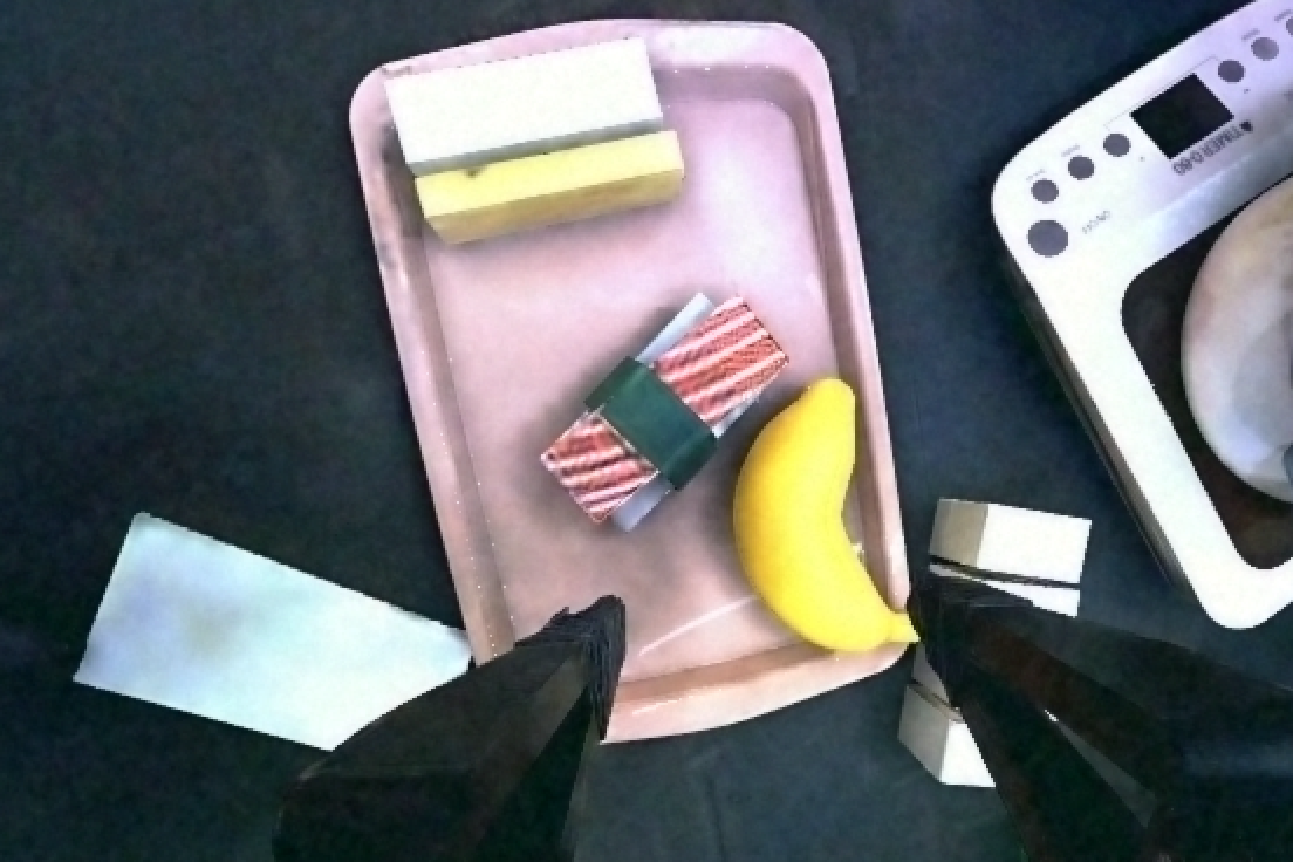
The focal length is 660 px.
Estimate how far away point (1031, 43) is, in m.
0.236
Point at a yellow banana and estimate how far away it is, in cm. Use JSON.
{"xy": [809, 500], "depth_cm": 20.3}
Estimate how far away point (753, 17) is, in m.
0.222
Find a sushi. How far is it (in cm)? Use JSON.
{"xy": [696, 352], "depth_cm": 19.3}
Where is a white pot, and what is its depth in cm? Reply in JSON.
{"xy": [1228, 352], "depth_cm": 19.2}
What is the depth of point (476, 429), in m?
0.219
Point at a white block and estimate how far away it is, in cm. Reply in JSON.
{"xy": [1059, 553], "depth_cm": 21.4}
